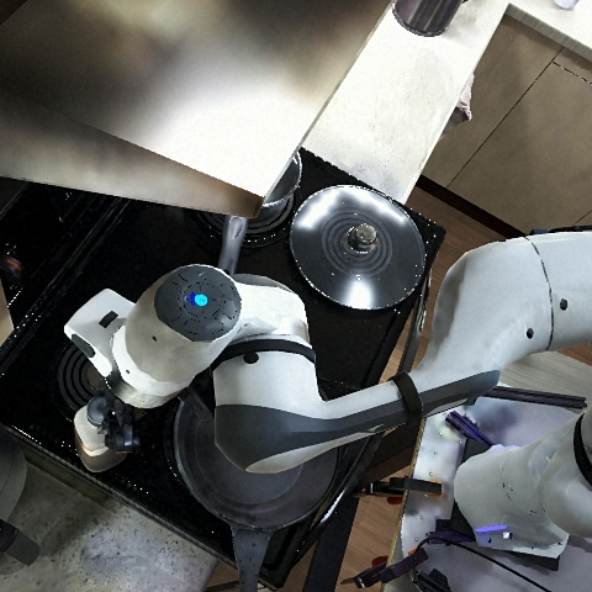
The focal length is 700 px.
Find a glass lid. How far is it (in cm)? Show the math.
Pixel: (368, 260)
Edges: (293, 216), (420, 279)
Apparent size = sqrt((420 - 293)^2 + (279 - 216)^2) = 142 px
True size ≈ 26.6 cm
Depth = focal length * true size / apparent size = 700 * 26.6 / 142 = 131.1 cm
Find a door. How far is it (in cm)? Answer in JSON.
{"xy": [559, 115], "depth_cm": 202.0}
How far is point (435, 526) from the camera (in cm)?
123.2
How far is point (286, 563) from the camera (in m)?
1.069
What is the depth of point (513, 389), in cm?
135.7
